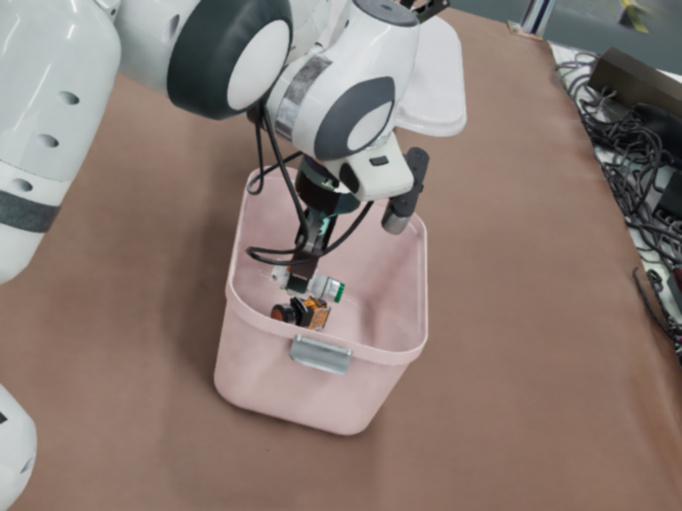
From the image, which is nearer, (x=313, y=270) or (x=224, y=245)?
(x=313, y=270)

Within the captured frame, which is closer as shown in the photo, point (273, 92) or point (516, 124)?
point (273, 92)

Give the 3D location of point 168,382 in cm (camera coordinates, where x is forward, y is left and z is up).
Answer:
(161.2, 19.4, -14.3)

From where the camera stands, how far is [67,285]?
5.559 feet

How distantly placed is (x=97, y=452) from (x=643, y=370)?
790 mm

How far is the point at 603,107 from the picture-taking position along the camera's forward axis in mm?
2625

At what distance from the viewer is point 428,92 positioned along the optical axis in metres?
1.83

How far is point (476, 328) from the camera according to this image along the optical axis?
6.213ft

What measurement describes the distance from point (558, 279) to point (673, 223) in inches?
12.49

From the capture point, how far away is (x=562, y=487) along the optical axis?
1.68m

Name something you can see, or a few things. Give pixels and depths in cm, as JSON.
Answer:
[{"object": "long dark box", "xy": [628, 69], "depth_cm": 264.3}]

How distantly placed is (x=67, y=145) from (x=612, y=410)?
1102 mm

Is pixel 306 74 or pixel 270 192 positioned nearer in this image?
pixel 306 74

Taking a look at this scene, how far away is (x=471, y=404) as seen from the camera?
1.76 meters

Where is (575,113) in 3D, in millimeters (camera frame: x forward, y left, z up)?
(2513, -412, 249)

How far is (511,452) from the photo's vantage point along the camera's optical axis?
1.71 m

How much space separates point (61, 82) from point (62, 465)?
0.67 meters

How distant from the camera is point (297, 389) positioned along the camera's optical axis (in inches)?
62.28
